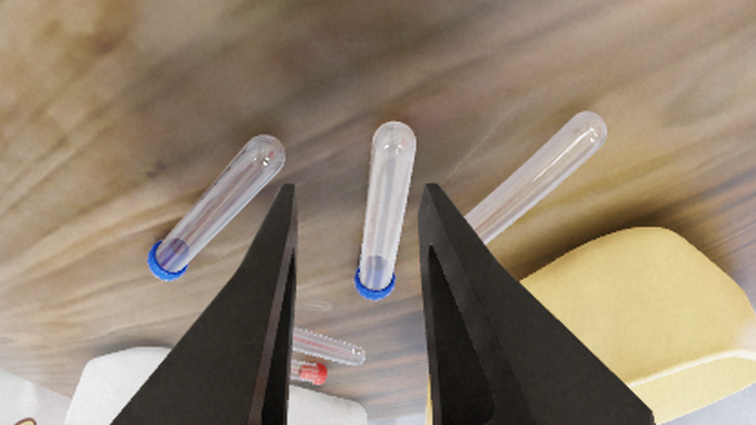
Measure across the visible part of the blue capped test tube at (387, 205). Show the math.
Real span: about 1.1 cm
Endpoints: (367, 203), (404, 208)
Span in pixels = sqrt((404 - 367)^2 + (208 - 203)^2) = 37 px
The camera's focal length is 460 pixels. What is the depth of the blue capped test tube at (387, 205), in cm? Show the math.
Depth = focal length * real span / span in pixels = 460 * 1.1 / 37 = 13.7 cm
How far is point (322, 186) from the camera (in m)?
0.141
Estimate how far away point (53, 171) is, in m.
0.141
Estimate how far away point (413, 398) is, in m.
0.345
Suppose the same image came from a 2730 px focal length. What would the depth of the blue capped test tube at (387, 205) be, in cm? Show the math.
Depth = focal length * real span / span in pixels = 2730 * 1.1 / 37 = 81.2 cm
